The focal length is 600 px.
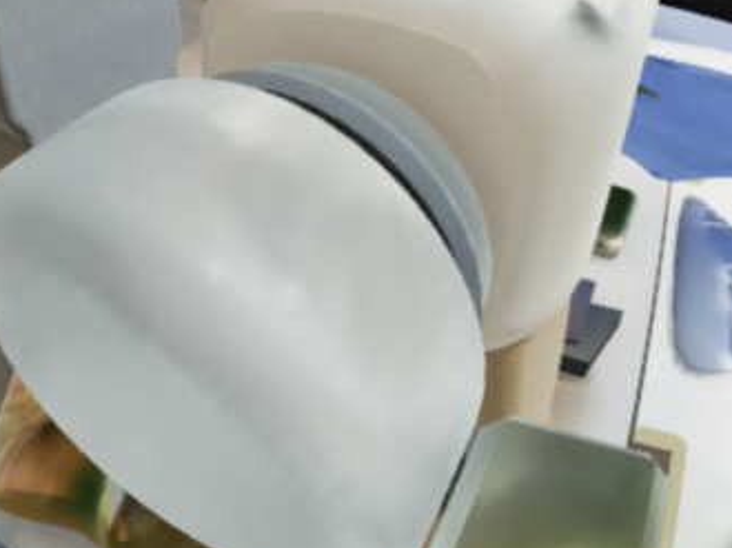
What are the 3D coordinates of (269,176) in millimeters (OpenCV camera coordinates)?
(-11, -11, 69)

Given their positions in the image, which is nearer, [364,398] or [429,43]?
[364,398]

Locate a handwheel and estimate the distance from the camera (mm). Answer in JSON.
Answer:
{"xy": [189, 367], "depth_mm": 61}

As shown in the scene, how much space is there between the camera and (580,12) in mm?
101

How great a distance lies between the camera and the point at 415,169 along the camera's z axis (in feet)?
0.302

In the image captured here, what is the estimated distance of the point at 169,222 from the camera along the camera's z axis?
0.197 feet

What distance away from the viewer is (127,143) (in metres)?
0.068

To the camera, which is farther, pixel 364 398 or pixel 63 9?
pixel 63 9

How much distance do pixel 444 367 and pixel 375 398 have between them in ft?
0.049

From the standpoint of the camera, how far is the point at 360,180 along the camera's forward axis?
0.075 metres

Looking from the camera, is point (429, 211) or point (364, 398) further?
point (429, 211)

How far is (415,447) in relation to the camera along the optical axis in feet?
0.231

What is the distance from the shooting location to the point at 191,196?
0.208ft

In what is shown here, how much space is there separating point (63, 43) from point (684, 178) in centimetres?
50.7

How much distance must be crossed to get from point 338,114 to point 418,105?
2.0cm

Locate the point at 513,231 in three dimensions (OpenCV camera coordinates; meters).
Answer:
(0.028, -0.008, 0.113)

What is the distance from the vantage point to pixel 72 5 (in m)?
0.390

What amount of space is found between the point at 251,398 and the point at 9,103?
0.430m
